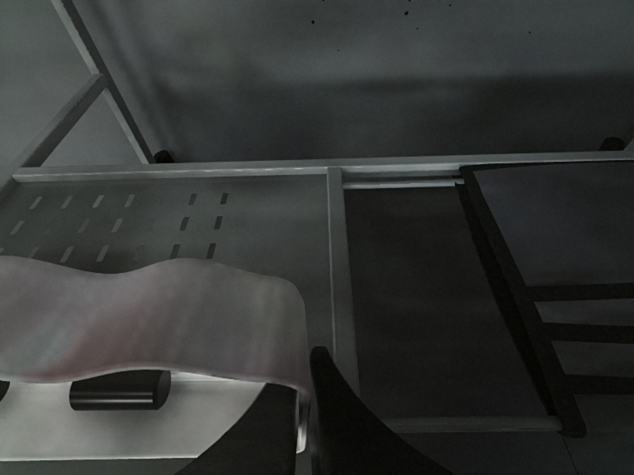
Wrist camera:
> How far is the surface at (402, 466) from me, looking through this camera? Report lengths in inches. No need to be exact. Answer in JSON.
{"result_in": 2}
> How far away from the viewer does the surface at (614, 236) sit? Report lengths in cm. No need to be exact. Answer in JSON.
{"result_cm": 33}
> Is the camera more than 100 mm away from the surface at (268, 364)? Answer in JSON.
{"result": false}
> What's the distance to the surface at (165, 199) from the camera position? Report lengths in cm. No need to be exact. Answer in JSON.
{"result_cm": 40}
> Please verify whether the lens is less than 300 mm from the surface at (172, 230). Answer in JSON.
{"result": false}
